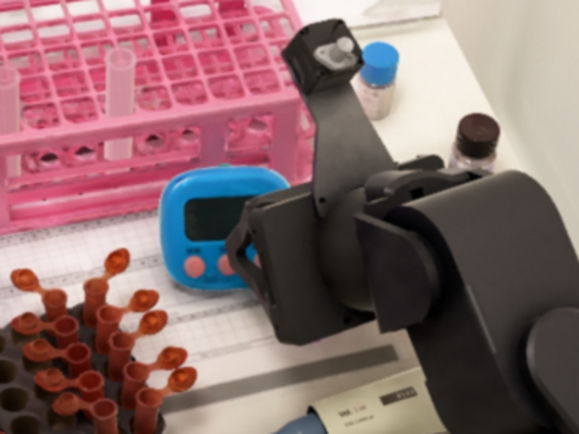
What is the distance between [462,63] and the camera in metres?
1.187

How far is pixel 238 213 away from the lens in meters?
1.045

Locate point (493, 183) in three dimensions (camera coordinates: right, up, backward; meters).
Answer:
(0.086, 0.014, -0.853)

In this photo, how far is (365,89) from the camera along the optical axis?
1131 mm

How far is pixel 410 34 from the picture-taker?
3.936 feet

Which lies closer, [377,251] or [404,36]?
[377,251]

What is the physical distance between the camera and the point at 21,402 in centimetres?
98.0

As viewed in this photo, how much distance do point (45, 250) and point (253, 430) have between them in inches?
6.16

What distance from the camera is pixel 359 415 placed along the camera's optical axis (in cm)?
98.1

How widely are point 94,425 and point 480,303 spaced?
224 mm

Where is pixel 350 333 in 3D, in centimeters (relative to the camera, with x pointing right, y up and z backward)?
(3.2, -6.1, -104.6)

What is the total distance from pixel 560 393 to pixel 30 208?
370 mm

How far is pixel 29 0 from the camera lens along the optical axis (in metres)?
1.094

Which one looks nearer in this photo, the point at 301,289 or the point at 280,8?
the point at 301,289

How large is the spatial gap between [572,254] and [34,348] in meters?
0.273

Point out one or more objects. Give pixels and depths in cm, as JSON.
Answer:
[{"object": "translucent tube", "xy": [115, 60], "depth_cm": 103.1}, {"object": "pink tube rack", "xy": [58, 86], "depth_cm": 113.8}, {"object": "orange microtube", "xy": [154, 320], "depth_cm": 98.0}]

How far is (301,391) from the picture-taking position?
3.343 feet

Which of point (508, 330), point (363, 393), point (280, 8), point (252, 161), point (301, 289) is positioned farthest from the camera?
point (280, 8)
